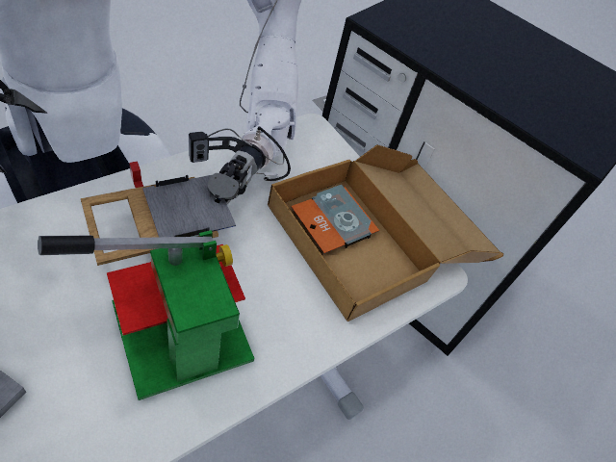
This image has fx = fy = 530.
In this image, the depth of the brown cardboard box located at <396, 255> is roughly 1.12 m.
Taking depth into account, the brown cardboard box located at <396, 255> and the point at <305, 380> are 0.34 m apart.
The estimated depth of the green press located at <170, 317> from the camera is 0.76 m.
The point at <89, 188> is at a depth of 1.10 m.
The direct distance between the green press located at <170, 317> and the flat rectangular panel located at <171, 199> works out to 0.32 m.
The distance between the lens and the cabinet drawer located at <350, 94> is 1.45 m.
